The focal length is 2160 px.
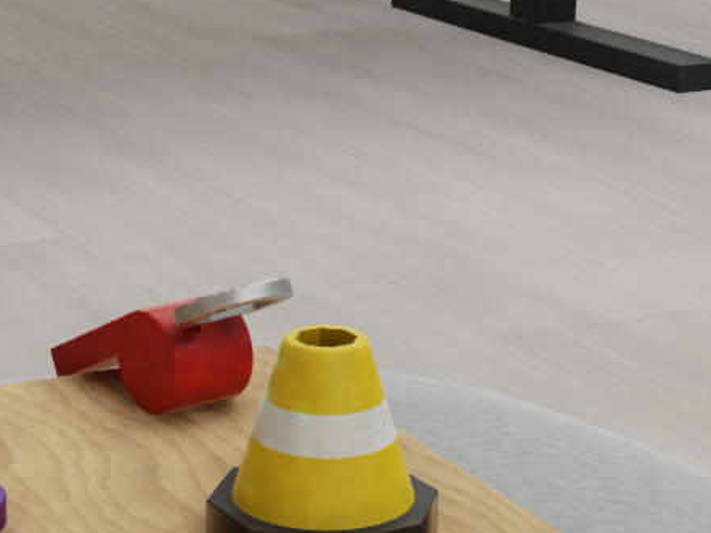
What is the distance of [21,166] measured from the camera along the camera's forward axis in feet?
7.266

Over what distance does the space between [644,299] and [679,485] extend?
1.357 m

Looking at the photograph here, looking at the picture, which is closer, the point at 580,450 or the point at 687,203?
the point at 580,450

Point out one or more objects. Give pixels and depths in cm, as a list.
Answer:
- red whistle (198, 370): 37.8 cm
- yellow cone (329, 413): 31.4 cm

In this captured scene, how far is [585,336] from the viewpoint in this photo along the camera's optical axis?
5.597 ft

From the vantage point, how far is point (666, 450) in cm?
146.9

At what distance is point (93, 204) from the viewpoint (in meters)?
2.069

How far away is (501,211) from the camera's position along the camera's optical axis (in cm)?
207.5

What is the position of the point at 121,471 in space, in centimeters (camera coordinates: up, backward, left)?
(-3.4, -35.8, 3.9)

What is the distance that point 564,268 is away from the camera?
1.888 m

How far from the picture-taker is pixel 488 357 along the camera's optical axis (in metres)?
1.651

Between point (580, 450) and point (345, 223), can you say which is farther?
point (345, 223)

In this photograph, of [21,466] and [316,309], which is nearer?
[21,466]

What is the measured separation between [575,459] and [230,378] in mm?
108

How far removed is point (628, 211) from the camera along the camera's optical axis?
2.085 meters

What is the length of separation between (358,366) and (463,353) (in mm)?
1345

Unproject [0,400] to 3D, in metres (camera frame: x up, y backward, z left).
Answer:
(-0.024, -0.390, 0.064)

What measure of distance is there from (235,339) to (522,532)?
7.2cm
